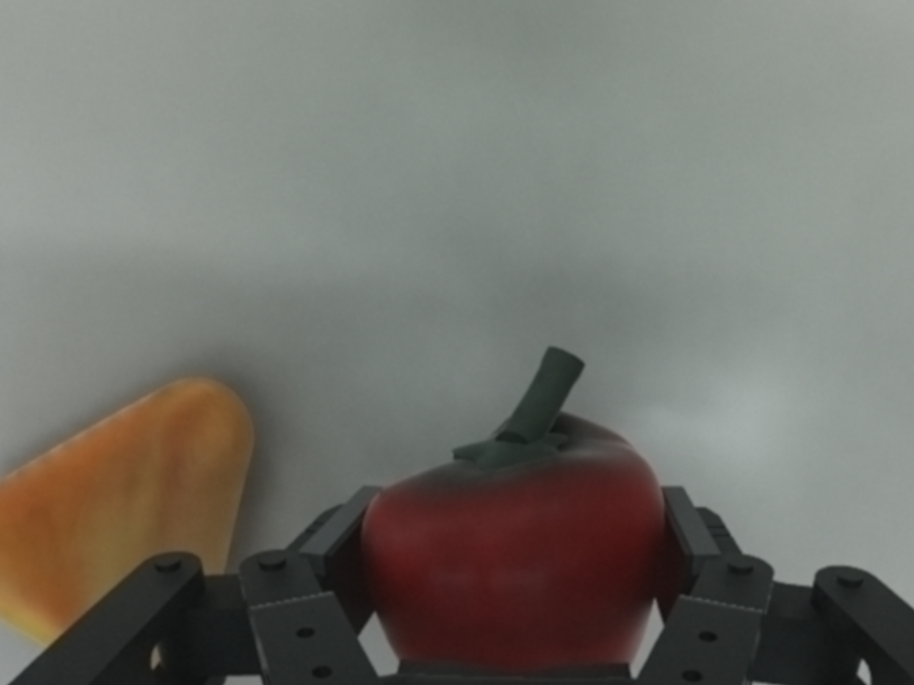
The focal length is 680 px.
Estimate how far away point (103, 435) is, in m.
0.153
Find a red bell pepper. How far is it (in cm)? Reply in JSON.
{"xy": [478, 546], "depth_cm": 11.2}
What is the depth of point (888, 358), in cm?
19.8
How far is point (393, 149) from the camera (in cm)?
17.8
